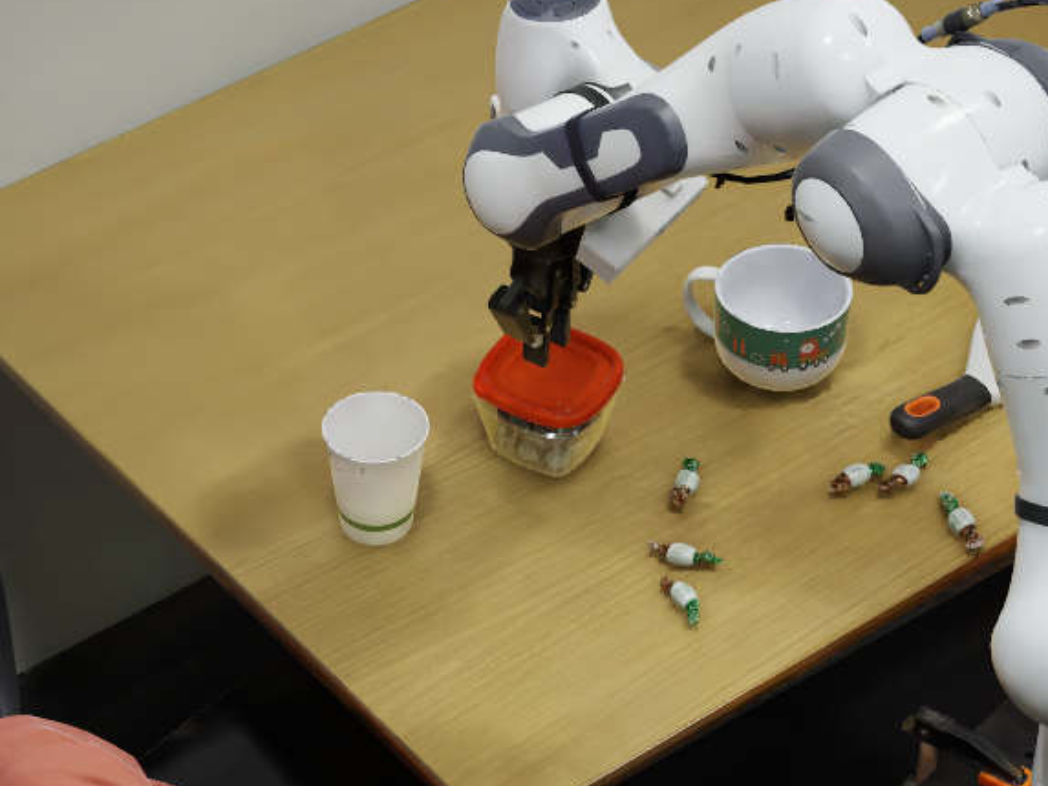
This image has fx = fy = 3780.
**Question:** Give me the longest visible dimension of the white paper cup at (375,437). Report lengths in feet.
**Answer:** 0.4

**Question:** Now find how far the white paper cup at (375,437) is from the transparent yellow container at (518,439). Report lengths in feet.
**Answer:** 0.4

**Question:** Estimate the distance from the camera to the transparent yellow container at (518,439). Report lengths in feet.
**Answer:** 10.5

